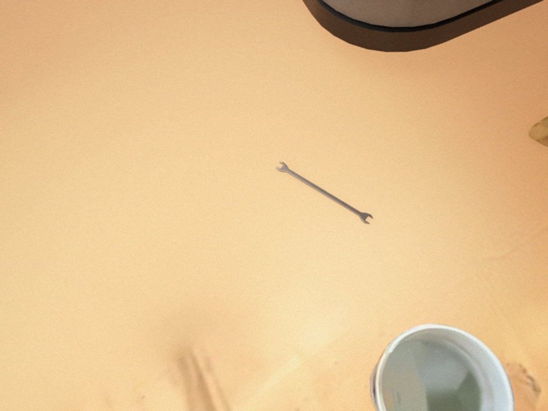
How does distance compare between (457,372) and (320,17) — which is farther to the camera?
(320,17)

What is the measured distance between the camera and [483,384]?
42.7cm

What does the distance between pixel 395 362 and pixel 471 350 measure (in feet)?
0.271

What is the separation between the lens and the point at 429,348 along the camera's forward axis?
468 millimetres

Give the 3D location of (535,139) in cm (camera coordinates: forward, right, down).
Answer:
(63.2, 38.8, -9.7)

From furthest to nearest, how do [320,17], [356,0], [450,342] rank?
[320,17], [356,0], [450,342]

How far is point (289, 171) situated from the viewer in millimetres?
648

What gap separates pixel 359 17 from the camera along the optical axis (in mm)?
622

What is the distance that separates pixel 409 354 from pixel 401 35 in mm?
442

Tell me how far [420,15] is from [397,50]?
0.064 meters

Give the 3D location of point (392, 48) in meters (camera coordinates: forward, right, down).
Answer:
(0.647, 0.179, -0.239)

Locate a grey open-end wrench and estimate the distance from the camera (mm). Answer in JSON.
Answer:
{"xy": [284, 168], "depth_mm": 651}

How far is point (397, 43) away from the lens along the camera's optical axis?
636 millimetres

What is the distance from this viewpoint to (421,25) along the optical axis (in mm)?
615

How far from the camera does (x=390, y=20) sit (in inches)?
23.83

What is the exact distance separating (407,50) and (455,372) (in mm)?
457

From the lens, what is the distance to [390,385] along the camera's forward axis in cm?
45.7

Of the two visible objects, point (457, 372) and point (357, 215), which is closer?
point (457, 372)
